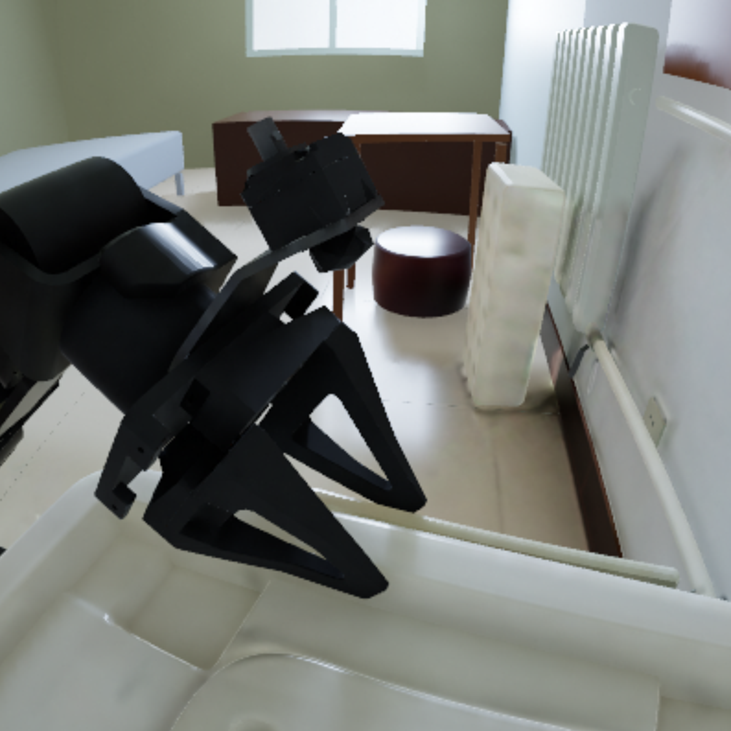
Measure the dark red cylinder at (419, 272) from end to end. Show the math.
Physical size ≈ 34.1 cm
Endpoints: (372, 272), (471, 272)
Size in the image = 471 − 372 = 99 px
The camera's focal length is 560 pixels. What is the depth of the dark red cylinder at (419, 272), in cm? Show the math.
Depth = focal length × physical size / size in the image = 560 × 34.1 / 99 = 192.9 cm
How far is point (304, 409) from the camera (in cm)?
22.0
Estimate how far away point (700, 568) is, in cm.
58.9
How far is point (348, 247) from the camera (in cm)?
14.0
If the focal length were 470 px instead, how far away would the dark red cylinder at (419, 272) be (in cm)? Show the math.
Depth = focal length × physical size / size in the image = 470 × 34.1 / 99 = 161.9 cm
